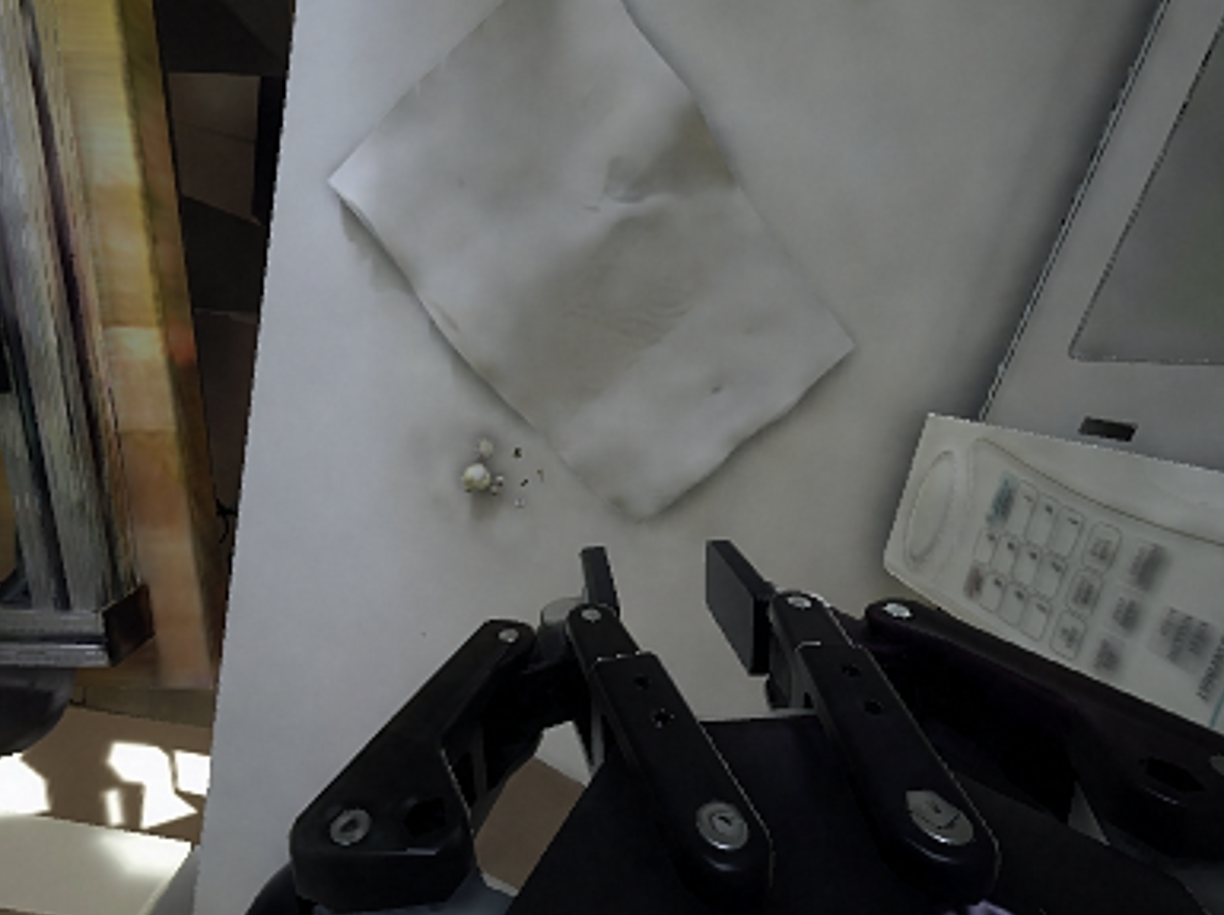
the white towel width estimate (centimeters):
18.1
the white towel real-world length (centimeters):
27.4
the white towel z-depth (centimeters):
30.6
